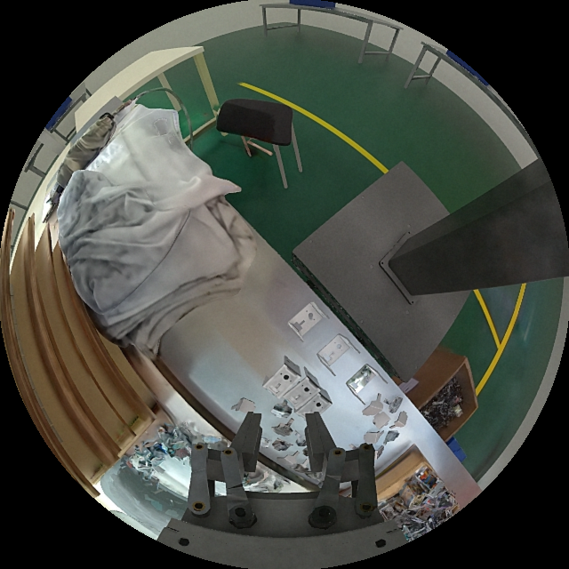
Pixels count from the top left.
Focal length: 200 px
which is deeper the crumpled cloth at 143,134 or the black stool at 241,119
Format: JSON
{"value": "black stool"}
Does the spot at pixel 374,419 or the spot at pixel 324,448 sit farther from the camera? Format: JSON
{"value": "spot at pixel 374,419"}
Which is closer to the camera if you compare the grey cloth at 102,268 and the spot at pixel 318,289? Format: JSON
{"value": "grey cloth at 102,268"}
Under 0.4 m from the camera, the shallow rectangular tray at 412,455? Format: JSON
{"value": true}
